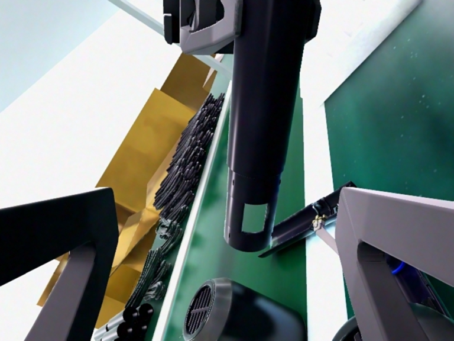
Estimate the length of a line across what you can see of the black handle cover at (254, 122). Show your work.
Physical size: about 3.4 cm
Endpoints: (229, 118), (291, 128)
Size in pixels = sqrt((291 - 229)^2 + (128 - 118)^2) = 63 px
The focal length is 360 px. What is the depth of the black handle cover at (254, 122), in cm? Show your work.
Distance from the camera = focal length * physical size / size in pixels = 360 * 3.4 / 63 = 19.4 cm
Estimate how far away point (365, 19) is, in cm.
49.0
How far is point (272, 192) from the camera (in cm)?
21.7
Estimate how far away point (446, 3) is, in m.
0.407
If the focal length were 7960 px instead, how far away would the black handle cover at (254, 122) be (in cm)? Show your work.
Distance from the camera = focal length * physical size / size in pixels = 7960 * 3.4 / 63 = 429.6 cm
